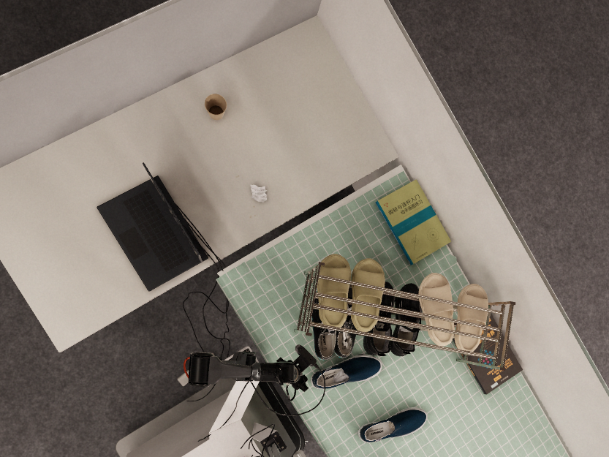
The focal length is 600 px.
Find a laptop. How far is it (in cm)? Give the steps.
Location: (152, 232)
Opposite edges: (127, 190), (179, 275)
Size in the image = √((179 - 127)² + (275 - 190)²) = 100 px
Real size ≈ 34.2 cm
Distance = focal length × real size / size in the image = 600 × 34.2 / 100 = 205.2 cm
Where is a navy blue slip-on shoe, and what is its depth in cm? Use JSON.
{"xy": [368, 367], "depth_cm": 219.8}
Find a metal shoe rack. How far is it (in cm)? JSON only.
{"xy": [316, 267], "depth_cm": 189.1}
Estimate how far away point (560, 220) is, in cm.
332.5
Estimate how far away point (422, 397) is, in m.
2.294
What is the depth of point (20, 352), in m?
2.696
